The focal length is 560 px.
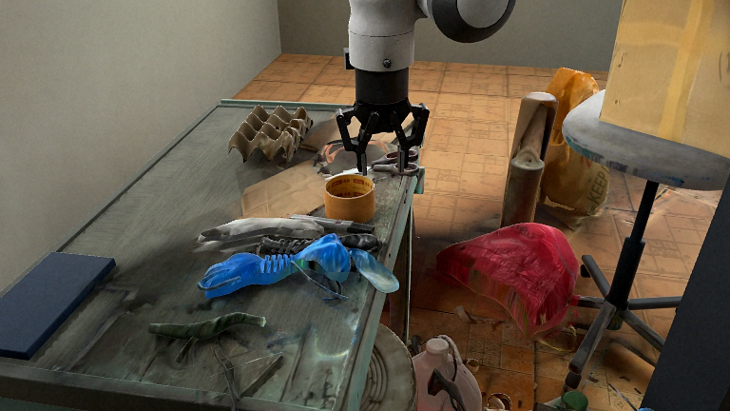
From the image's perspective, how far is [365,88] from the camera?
76.5 centimetres

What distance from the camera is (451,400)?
1.029m

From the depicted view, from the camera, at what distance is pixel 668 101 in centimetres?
118.9

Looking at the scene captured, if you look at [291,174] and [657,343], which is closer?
[291,174]

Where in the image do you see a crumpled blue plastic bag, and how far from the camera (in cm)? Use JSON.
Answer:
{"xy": [328, 249], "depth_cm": 73.4}

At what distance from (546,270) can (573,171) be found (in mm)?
610

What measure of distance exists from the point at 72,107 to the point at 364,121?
5.130ft

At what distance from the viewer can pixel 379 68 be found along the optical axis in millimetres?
737

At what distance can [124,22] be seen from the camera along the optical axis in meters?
2.200

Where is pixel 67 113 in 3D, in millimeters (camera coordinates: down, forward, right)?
(-317, 1951, -1028)

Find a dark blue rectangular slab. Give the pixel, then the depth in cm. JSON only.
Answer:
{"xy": [52, 282], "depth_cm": 74.0}

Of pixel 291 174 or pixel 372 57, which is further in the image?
pixel 291 174

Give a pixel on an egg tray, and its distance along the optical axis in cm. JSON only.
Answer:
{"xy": [277, 127], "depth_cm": 108.3}

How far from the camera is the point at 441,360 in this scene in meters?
1.066

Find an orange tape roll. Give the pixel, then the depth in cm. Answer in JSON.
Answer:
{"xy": [337, 190], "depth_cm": 90.8}

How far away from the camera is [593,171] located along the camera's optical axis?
2.048m

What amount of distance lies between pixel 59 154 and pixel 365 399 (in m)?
1.569

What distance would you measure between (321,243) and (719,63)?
0.883 m

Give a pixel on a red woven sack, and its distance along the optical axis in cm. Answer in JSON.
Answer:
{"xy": [534, 288], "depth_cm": 155.3}

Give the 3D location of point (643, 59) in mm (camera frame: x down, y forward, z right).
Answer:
(-310, 1197, 593)

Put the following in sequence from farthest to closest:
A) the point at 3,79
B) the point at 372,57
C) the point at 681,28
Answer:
the point at 3,79 > the point at 681,28 > the point at 372,57

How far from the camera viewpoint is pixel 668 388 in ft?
3.278

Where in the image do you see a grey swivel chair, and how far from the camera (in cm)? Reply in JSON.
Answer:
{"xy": [670, 162], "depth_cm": 115.5}
